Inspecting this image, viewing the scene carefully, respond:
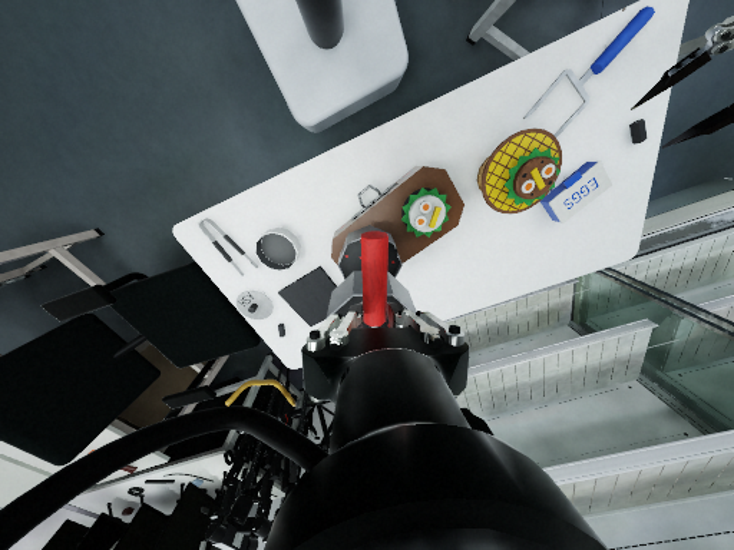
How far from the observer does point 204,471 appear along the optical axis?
3.872ft

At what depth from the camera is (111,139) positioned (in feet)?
3.466

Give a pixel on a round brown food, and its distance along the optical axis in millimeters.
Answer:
(538, 172), 406 millimeters

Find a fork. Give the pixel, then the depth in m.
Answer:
[647, 16], 0.390 m

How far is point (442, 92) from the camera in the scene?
101.7 cm

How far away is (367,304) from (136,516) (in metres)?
1.852

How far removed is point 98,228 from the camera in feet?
4.087

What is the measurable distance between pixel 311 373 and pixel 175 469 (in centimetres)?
176.0

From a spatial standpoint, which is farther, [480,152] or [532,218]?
[532,218]

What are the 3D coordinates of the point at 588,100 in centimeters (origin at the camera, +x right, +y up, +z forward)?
(47.7, 37.5, 46.1)

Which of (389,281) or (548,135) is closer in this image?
(389,281)

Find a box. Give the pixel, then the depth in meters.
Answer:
[579,188], 0.514 meters

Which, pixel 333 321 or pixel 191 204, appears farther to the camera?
pixel 191 204

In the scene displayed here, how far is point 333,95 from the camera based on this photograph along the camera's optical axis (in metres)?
0.807

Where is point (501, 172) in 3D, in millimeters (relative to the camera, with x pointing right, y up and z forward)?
(276, 211, 440)

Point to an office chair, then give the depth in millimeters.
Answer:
(59, 393), 811 millimeters

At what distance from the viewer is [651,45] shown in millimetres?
427

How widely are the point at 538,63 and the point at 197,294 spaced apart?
4.356 feet

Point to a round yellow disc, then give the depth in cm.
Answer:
(498,172), 44.0 cm

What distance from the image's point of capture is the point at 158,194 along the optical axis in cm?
117.7

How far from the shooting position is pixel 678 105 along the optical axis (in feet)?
3.522

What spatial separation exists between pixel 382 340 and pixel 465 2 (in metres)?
1.449
